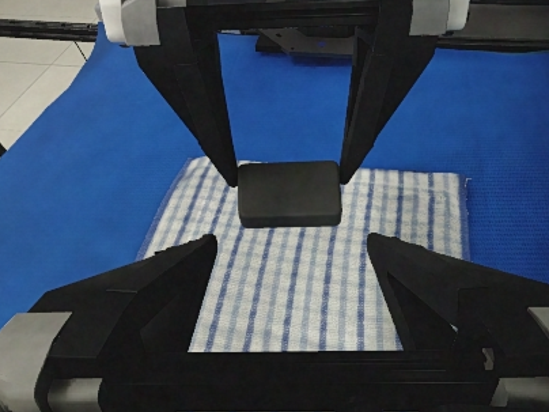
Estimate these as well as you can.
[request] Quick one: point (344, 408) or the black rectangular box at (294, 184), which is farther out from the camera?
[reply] the black rectangular box at (294, 184)
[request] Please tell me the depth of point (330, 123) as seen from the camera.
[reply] approx. 42.3 cm
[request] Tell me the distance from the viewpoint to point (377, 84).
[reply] approx. 16.2 cm
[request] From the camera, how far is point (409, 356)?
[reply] approx. 8.7 cm
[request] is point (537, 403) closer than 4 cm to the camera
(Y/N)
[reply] N
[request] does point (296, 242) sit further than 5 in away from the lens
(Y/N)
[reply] Y
